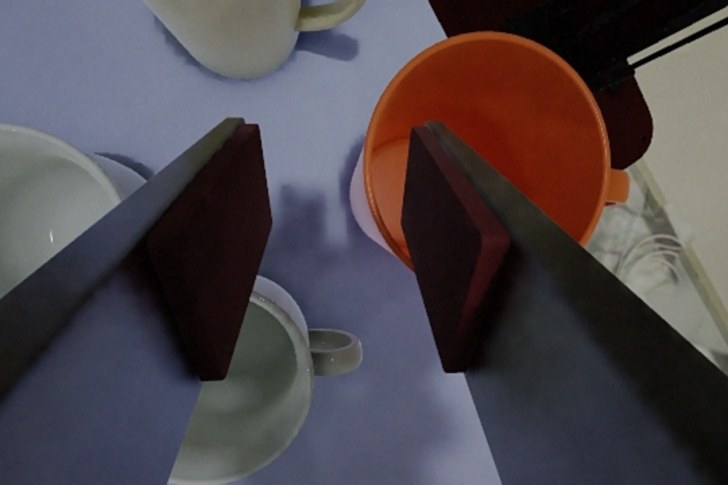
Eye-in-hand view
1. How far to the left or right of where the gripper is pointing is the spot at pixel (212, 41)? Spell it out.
left two inches
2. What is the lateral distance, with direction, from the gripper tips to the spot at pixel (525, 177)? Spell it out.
right three inches
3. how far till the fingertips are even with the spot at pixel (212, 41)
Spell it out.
four inches
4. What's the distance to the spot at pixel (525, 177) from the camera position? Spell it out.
six inches
